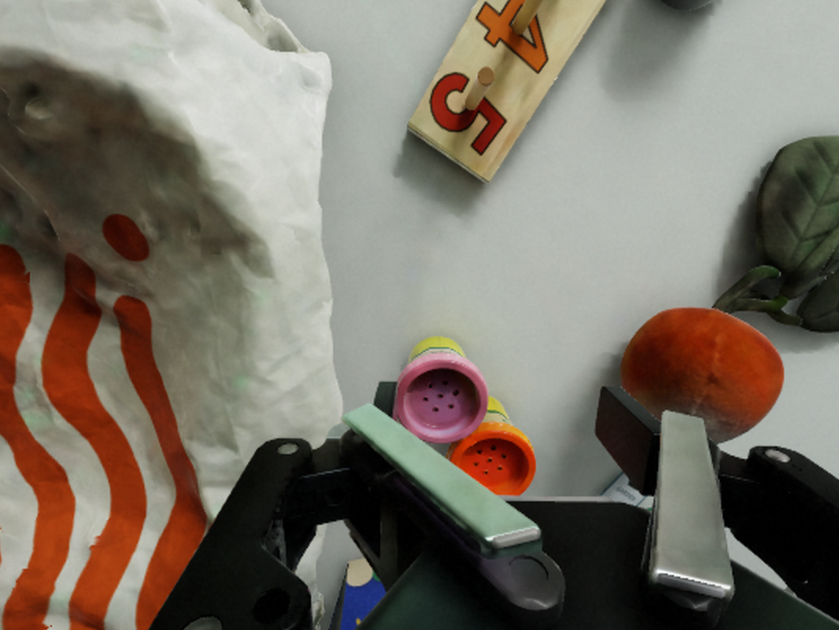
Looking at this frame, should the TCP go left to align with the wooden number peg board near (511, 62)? No.
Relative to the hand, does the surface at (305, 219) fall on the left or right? left
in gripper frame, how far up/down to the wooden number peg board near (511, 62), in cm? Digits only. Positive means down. -14.4
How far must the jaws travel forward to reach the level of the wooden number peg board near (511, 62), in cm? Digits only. 8.0
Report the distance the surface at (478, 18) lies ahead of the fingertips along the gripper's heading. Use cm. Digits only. 8.0
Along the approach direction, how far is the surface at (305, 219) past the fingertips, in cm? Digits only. 2.0
